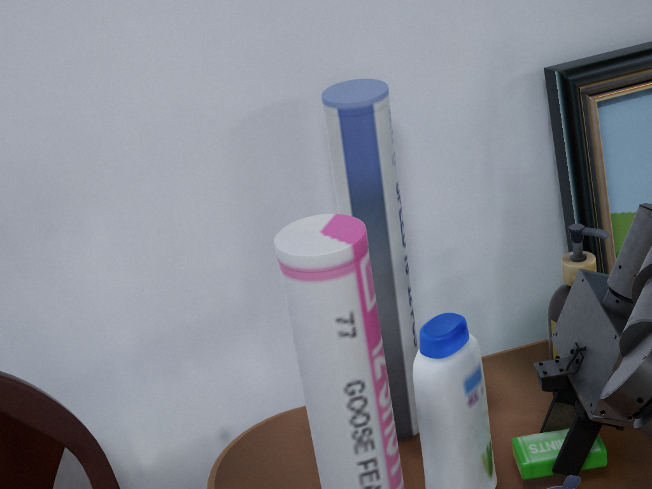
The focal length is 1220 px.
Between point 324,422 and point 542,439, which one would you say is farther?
point 542,439

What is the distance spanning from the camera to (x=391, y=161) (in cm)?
121.7

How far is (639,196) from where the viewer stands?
1.388 metres

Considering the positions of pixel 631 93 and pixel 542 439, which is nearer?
pixel 542 439

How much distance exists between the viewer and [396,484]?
1032 mm

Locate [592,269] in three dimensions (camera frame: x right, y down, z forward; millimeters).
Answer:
(281, 27, 1290)

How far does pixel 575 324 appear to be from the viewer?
3.920ft

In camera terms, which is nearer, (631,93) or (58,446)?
(58,446)

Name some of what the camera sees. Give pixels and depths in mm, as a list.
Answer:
- white lotion bottle [453, 395]: 1150 mm
- pink white cylinder [355, 411]: 977 mm

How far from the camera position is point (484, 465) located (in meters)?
1.210

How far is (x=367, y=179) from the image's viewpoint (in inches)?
47.59

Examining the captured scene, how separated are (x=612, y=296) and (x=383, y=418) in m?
0.278

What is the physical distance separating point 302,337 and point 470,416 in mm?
282

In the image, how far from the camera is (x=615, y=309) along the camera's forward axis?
1137 millimetres

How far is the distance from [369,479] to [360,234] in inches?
8.54

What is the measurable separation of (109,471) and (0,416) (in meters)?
0.131

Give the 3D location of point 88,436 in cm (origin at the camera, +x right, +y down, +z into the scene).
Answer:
(-24.2, 19.5, 124.2)

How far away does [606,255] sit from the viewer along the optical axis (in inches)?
54.40
